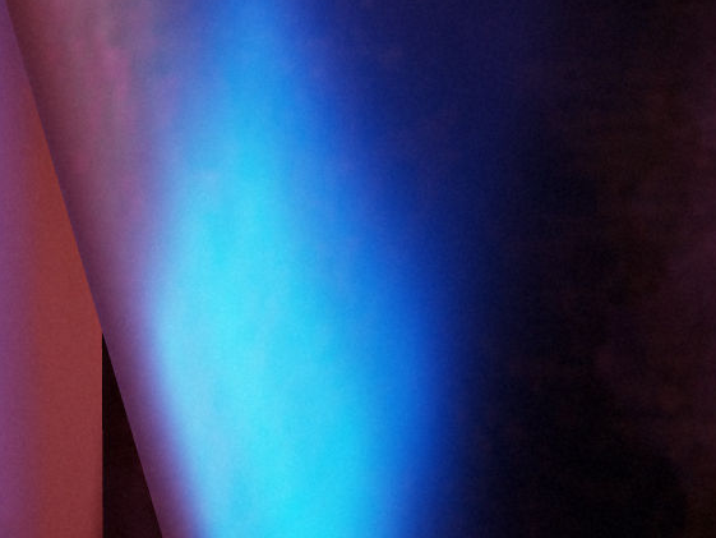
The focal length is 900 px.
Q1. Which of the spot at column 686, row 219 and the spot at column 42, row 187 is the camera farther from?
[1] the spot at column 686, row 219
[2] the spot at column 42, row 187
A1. [2] the spot at column 42, row 187

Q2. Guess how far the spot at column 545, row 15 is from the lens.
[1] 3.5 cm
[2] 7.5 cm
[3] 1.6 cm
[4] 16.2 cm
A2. [1] 3.5 cm

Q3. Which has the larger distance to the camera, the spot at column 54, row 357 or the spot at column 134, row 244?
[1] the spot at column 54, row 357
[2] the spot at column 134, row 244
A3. [1] the spot at column 54, row 357

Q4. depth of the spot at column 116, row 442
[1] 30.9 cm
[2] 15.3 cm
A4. [2] 15.3 cm

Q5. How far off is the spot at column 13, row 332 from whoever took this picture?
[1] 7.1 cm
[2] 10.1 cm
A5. [2] 10.1 cm

